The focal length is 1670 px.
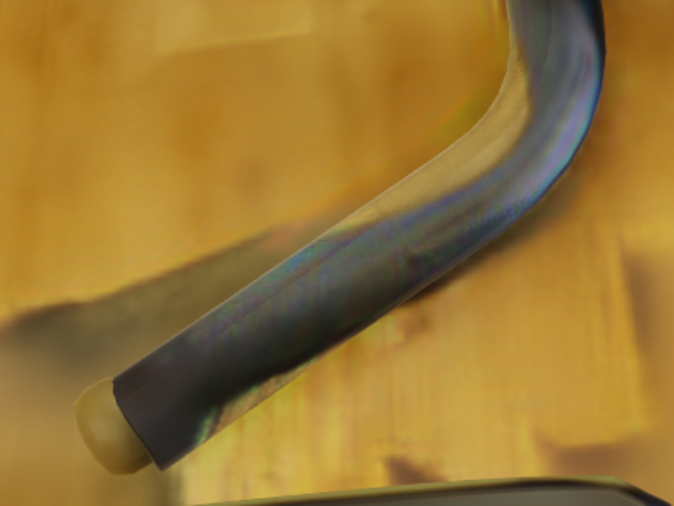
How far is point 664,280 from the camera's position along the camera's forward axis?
3.579ft

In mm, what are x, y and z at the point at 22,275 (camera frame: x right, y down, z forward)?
(-224, 16, 1196)

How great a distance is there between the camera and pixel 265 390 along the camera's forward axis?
1.067 meters

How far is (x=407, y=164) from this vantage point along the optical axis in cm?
118.1

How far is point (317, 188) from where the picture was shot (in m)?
1.185

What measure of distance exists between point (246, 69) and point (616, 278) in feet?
1.102

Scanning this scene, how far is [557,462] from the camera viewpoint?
1039mm

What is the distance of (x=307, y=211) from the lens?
117.6cm

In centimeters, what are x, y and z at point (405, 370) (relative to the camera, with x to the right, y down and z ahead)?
(4.5, 7.7, 109.4)

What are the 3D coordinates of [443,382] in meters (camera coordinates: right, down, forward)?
(0.069, 0.084, 1.084)

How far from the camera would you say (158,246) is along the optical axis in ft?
3.891

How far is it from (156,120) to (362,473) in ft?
1.109

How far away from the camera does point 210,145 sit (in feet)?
4.018

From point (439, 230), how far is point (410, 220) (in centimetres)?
2.0

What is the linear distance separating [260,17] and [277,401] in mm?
332

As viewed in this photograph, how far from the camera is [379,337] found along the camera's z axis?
1.111m
